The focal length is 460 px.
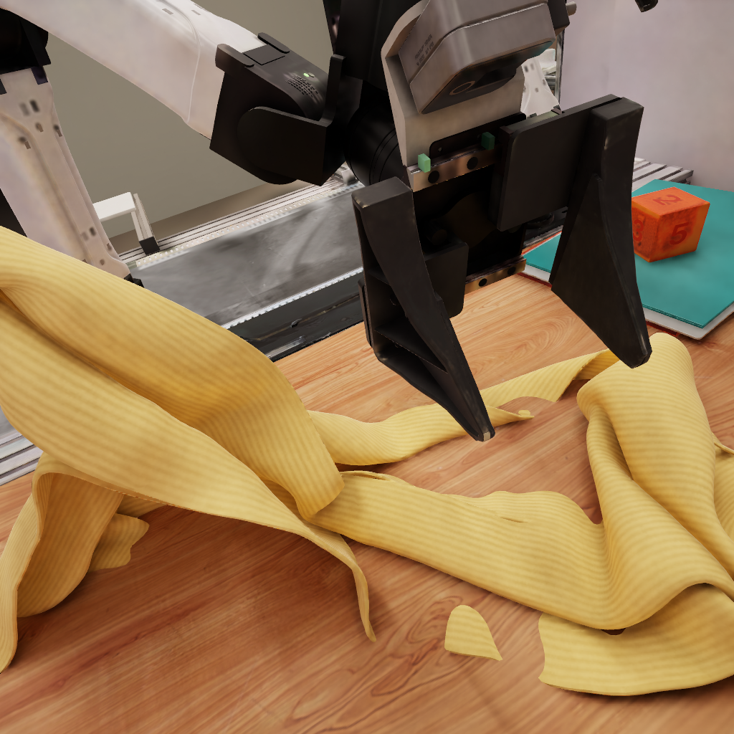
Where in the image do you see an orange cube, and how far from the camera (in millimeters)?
(659,224), 527 millimeters

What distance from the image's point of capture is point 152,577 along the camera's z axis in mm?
379

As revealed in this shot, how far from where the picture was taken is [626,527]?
11.33 inches

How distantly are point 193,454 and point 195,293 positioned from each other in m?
0.554

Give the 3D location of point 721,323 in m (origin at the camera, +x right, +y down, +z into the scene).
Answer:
(0.372, -0.046, 0.479)

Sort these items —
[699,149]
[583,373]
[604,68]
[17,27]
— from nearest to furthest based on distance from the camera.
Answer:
[17,27]
[583,373]
[699,149]
[604,68]

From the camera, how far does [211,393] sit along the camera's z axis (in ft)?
1.020

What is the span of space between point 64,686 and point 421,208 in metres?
0.404

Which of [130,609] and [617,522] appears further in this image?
[130,609]

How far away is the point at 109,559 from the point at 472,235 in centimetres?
40.0

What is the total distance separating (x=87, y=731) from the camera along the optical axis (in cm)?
30.1

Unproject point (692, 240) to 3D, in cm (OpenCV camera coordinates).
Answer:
(39.0, -15.2, 54.8)

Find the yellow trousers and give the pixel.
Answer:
(87, 376)

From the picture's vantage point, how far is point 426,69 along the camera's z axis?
166 mm

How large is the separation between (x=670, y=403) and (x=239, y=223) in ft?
2.910

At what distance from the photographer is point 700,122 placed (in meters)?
0.734

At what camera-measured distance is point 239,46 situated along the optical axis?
27.2 cm

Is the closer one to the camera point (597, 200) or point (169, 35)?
point (597, 200)

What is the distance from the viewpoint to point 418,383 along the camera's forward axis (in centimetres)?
24.0
